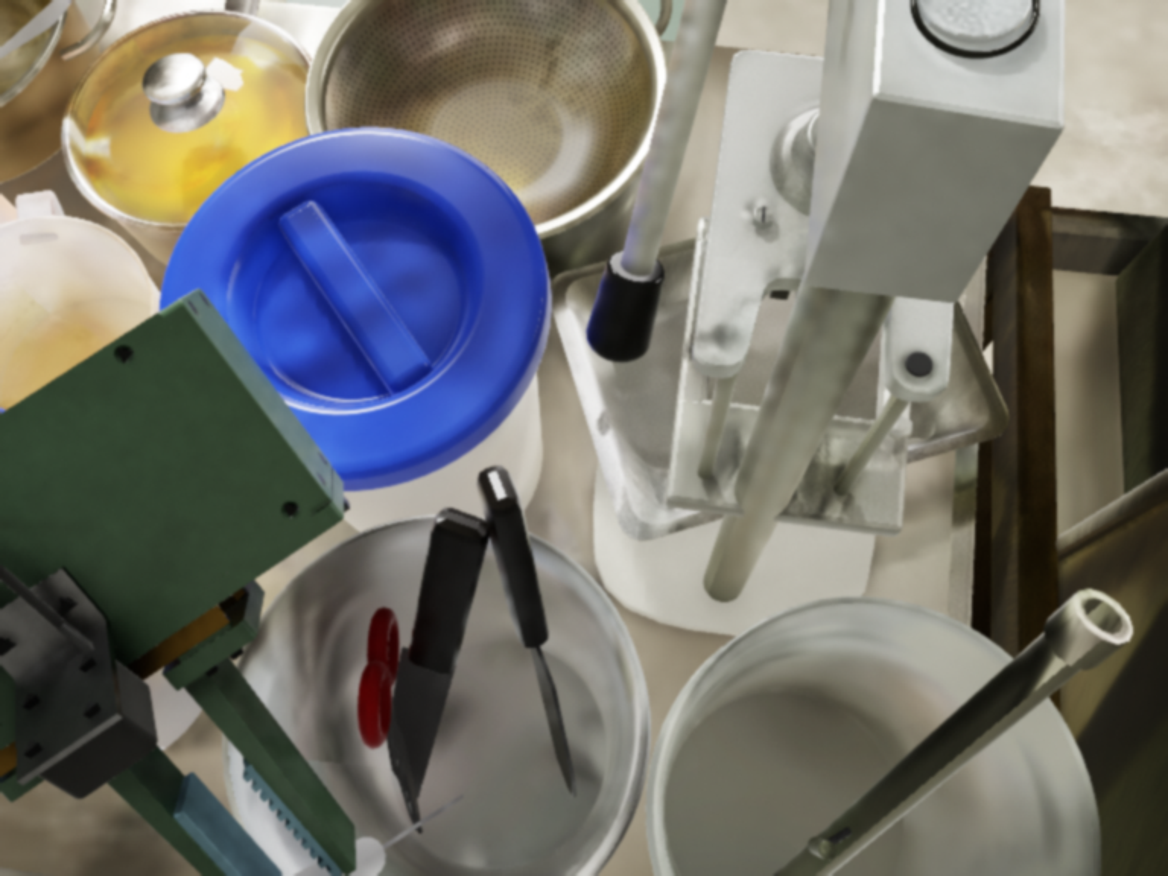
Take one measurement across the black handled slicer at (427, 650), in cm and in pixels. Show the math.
Physical span ~ 2.4 cm
Edges: (409, 646), (457, 658)
Apparent span = sqrt((457 - 409)**2 + (658 - 646)**2) = 49 px
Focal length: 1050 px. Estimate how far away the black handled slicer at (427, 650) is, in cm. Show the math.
Distance from the camera = focal length * physical span / apparent span = 1050 * 2.4 / 49 = 51.4 cm
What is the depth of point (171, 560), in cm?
27.3
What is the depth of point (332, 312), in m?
0.499
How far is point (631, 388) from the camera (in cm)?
71.3
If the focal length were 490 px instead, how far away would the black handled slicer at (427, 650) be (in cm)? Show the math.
Distance from the camera = focal length * physical span / apparent span = 490 * 2.4 / 49 = 24.0 cm
